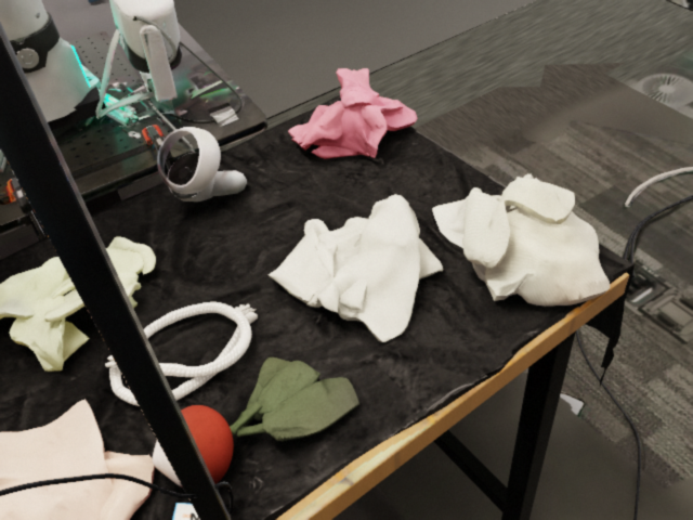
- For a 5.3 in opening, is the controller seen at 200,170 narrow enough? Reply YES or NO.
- YES
